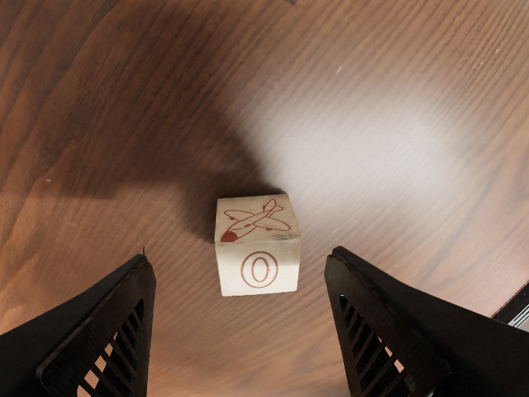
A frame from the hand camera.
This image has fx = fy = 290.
TCP vertical move in camera frame for the surface at (176, 394): down
sideways and up-down gripper shift to the surface at (94, 14): left: 5.3 cm; up: 8.4 cm
the surface at (176, 394) lateral side relative to the gripper: left
left or right from the gripper to the surface at (480, 148): right
forward gap from the gripper tips along the tool axis to the surface at (176, 394): 3.7 cm
forward reach from the jaw tips to the surface at (480, 148): 3.4 cm
